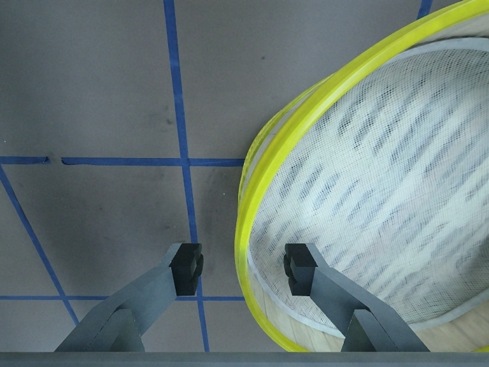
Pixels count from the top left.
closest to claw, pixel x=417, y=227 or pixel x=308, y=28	Pixel x=417, y=227.
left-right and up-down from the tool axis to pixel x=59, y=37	0.185m left and 0.155m up.
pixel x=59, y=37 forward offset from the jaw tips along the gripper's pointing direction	0.119m.
